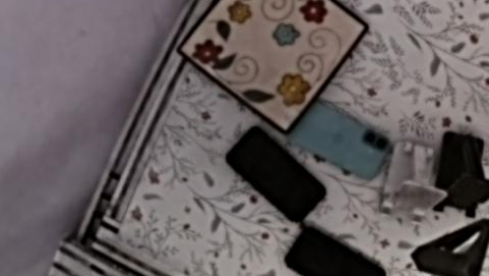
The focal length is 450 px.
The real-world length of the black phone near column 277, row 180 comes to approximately one hundred forty-eight millimetres.
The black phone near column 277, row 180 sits six hundred fifty-one millimetres from the camera.
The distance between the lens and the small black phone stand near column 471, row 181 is five hundred sixty-two millimetres.
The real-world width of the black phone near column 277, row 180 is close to seventy-one millimetres.
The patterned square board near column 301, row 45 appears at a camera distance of six hundred sixty-four millimetres.
